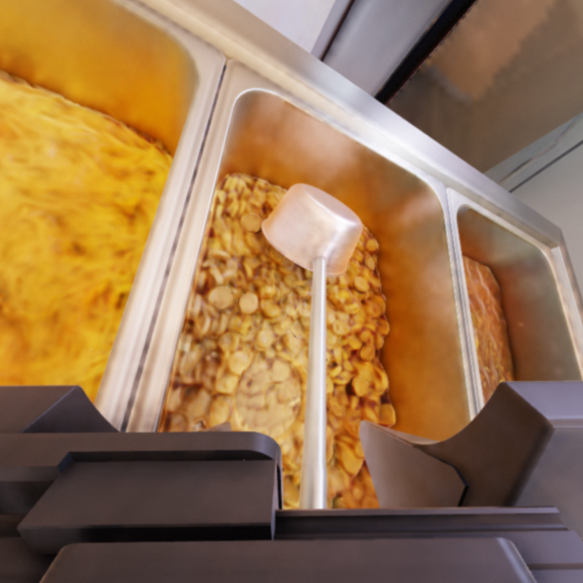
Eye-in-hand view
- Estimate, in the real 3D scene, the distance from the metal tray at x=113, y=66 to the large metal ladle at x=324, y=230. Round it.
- 27 centimetres
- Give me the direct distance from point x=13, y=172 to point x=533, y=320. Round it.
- 79 centimetres
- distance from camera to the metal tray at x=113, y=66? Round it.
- 27 centimetres
